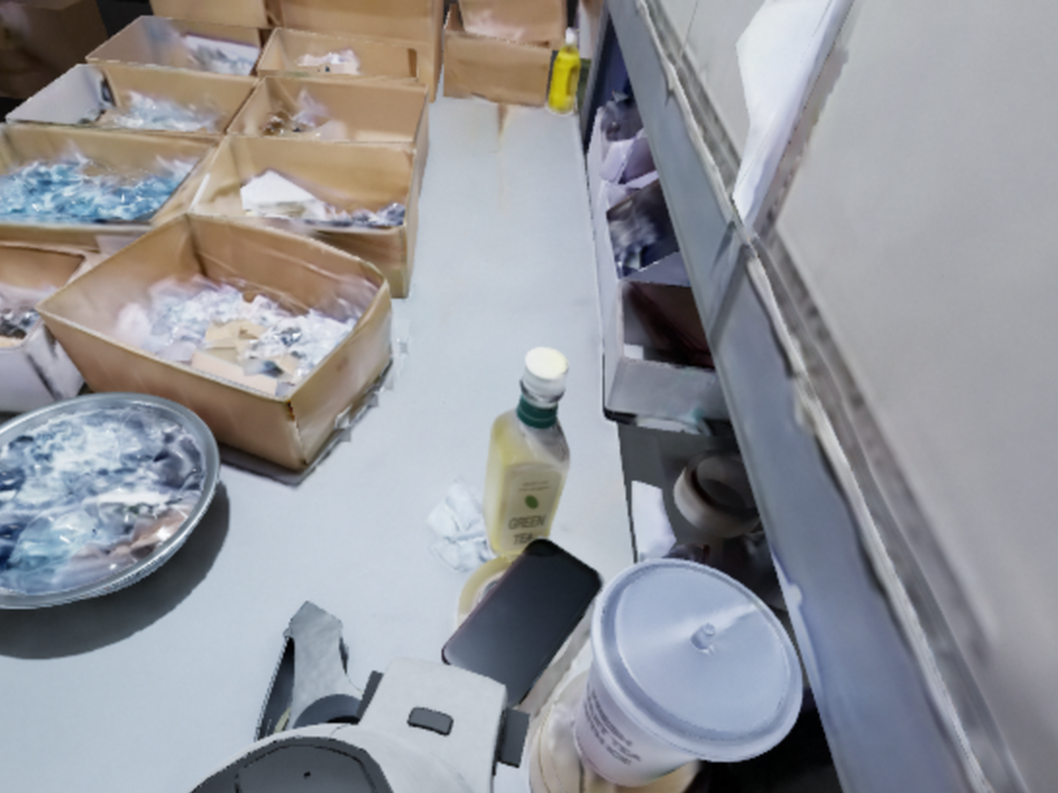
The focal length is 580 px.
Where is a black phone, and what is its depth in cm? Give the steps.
Location: (522, 625)
Opposite edges: (486, 593), (561, 646)
Apparent span = sqrt((561 - 486)**2 + (646 - 593)**2) = 92 px
Actual span ~ 8.3 cm
Depth = focal length * actual span / apparent span = 580 * 8.3 / 92 = 52.3 cm
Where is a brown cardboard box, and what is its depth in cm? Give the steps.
Location: (487, 70)
Opposite edges: (443, 49), (550, 62)
Apparent span = sqrt((550 - 443)**2 + (62 - 49)**2) = 108 px
Actual span ~ 25.4 cm
Depth = focal length * actual span / apparent span = 580 * 25.4 / 108 = 136.4 cm
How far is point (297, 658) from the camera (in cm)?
48.7
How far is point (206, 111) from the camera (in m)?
1.140
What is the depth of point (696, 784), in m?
0.393
